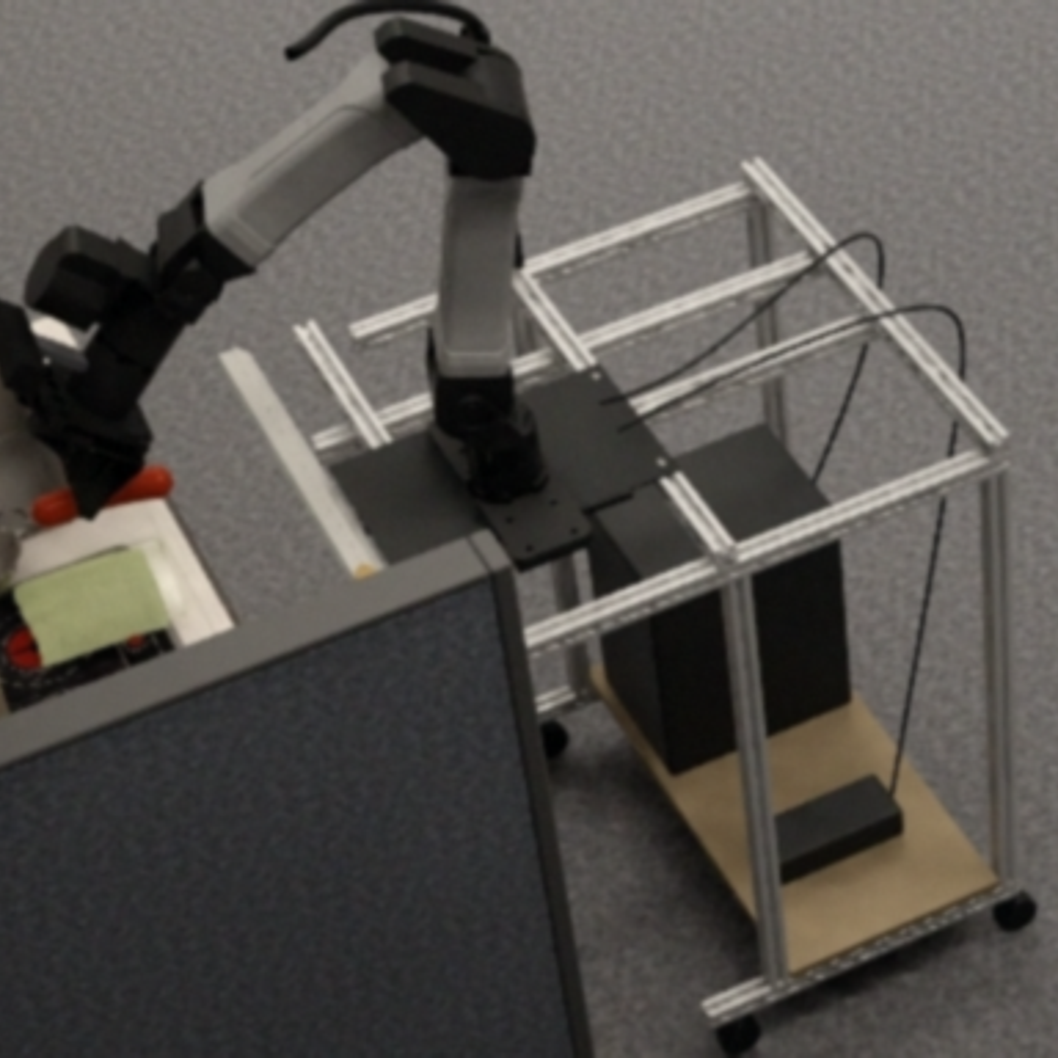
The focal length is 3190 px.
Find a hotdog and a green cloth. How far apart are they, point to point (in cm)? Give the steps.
Hotdog: at (139, 489), depth ≈ 257.0 cm
Green cloth: at (59, 624), depth ≈ 259.1 cm
Offset across the image ≈ 12.9 cm
Depth offset = 259.1 - 257.0 = 2.1 cm
Total distance = sqrt(offset across the image^2 + depth offset^2) = sqrt(12.9^2 + 2.1^2) = 13.1 cm
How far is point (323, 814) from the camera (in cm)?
230.5
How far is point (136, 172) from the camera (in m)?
4.161
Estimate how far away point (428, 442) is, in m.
2.717
